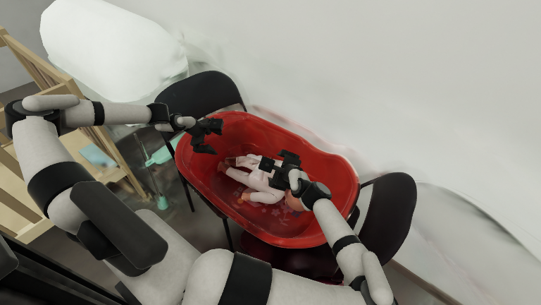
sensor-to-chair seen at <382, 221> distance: 782mm
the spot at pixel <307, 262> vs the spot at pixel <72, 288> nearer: the spot at pixel <72, 288>
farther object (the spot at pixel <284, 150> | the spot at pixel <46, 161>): the spot at pixel <284, 150>
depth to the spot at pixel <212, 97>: 1211mm
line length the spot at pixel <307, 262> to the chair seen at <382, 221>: 354mm
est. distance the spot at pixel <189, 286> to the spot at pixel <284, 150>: 529mm
